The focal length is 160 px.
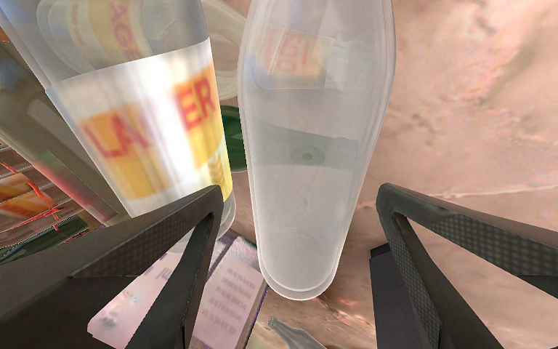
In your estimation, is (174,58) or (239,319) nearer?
(174,58)

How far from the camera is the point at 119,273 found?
3.3 cm

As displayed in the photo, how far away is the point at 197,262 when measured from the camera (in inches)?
2.58

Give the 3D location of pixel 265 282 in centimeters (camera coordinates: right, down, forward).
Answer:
(-2.4, 19.4, 29.4)

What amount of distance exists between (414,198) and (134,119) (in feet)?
0.392

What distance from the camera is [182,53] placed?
2.81 inches

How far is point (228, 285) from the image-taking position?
0.268m

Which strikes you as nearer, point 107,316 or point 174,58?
point 174,58

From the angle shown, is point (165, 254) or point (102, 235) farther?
point (165, 254)

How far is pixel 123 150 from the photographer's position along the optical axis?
0.249 ft

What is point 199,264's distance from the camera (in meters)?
0.065

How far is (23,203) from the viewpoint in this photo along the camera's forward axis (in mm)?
465

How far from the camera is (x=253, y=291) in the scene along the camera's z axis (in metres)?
0.278

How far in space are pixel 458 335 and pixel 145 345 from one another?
0.329 ft

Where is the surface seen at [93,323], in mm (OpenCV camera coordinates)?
(-215, 172, 190)

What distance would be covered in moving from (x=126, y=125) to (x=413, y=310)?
0.250 metres

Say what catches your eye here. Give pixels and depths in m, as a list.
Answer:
- clear bottle (346, 73): 0.050 m
